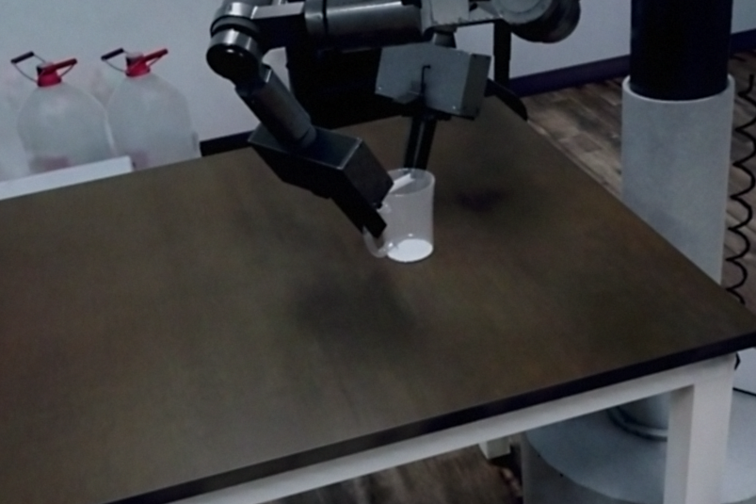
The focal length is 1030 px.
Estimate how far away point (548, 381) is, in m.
1.103
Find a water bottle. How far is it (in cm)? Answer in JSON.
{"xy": [164, 138], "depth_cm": 317.6}
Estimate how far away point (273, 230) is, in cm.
148.0
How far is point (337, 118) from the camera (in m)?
2.688
